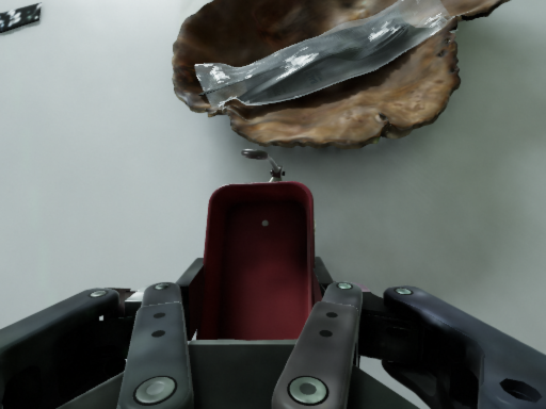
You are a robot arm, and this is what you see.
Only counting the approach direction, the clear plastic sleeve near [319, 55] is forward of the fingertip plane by 0.121 meters.
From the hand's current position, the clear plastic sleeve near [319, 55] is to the right.
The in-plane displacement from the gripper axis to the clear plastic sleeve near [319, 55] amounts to 0.045 meters to the right and 0.143 meters up.
